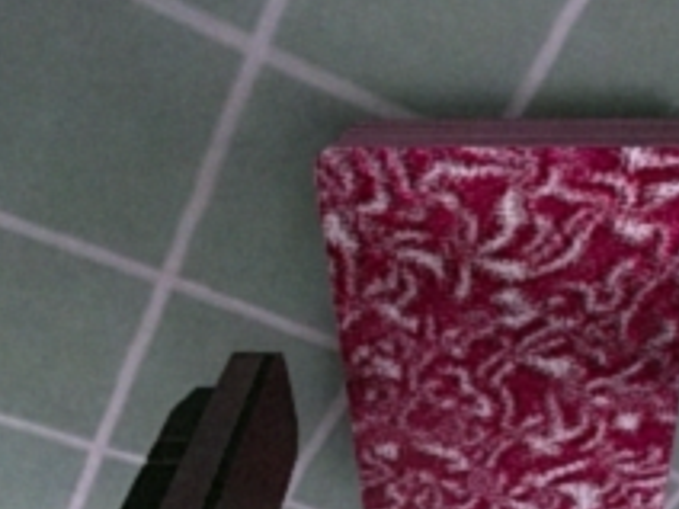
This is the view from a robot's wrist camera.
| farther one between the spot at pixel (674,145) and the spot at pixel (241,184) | the spot at pixel (241,184) |
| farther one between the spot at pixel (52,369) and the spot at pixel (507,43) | the spot at pixel (52,369) |
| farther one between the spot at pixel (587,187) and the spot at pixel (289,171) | the spot at pixel (289,171) |
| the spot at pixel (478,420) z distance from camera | 14cm |
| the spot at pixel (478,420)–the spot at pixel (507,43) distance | 6cm |
